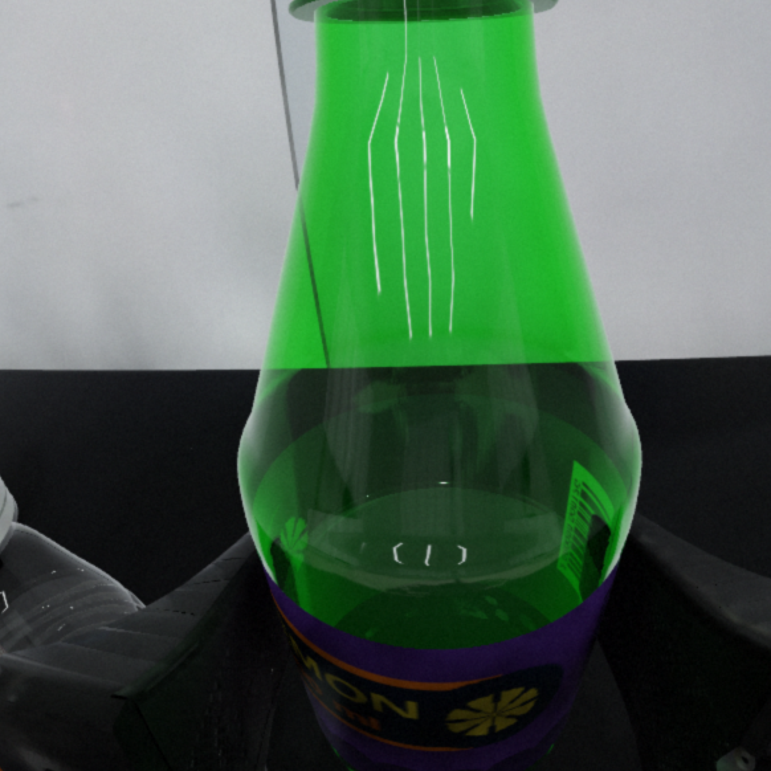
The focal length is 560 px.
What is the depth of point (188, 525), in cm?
30.4
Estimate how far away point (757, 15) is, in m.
0.28
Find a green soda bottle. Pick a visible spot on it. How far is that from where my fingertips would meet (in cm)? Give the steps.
Where the fingertips would meet: pixel (439, 548), depth ≈ 11.2 cm
Green soda bottle: pixel (453, 354), depth ≈ 5.5 cm
Forward = object depth − fingertip depth = 5.5 − 11.2 = -5.7 cm
Right of the fingertips ≈ -0.2 cm
Down from the fingertips ≈ -4.3 cm
Total distance = √(forward² + right² + down²) = √((-5.7)² + (-0.2)² + (-4.3)²) = 7.1 cm
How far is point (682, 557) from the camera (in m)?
0.08
